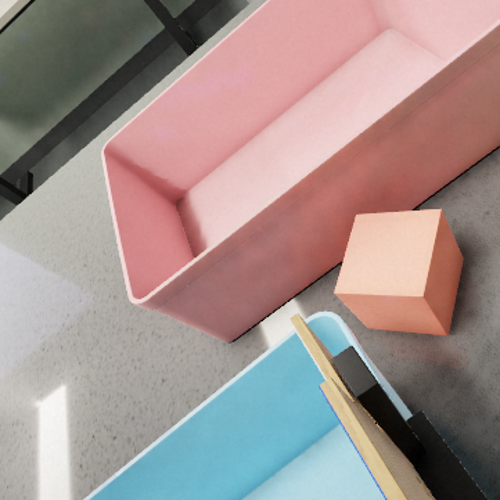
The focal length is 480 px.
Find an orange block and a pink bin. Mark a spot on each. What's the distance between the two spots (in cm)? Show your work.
Orange block: pixel (382, 269), depth ~ 30.3 cm
Pink bin: pixel (328, 63), depth ~ 51.6 cm
Difference across the image ~ 23.6 cm
Depth difference = 51.6 - 30.3 = 21.3 cm
Distance = sqrt(difference across the image**2 + depth difference**2) = sqrt(23.6**2 + 21.3**2) = 31.8 cm
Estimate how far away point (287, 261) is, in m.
0.37
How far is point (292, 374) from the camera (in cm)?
27.8
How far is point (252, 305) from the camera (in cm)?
39.2
